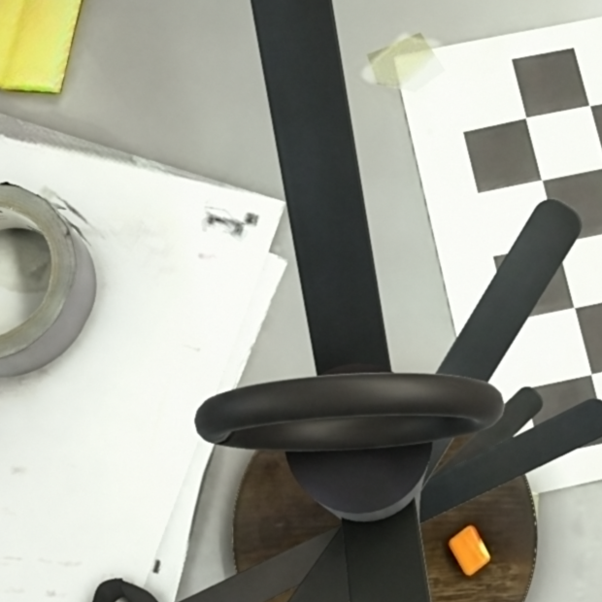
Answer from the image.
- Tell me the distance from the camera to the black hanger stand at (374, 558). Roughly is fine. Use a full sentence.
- The black hanger stand at (374, 558) sits 17cm from the camera.
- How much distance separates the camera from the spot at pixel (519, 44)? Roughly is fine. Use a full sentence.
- The camera is separated from the spot at pixel (519, 44) by 70cm.
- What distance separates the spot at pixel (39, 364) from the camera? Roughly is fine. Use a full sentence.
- The z-distance from the camera to the spot at pixel (39, 364) is 66cm.
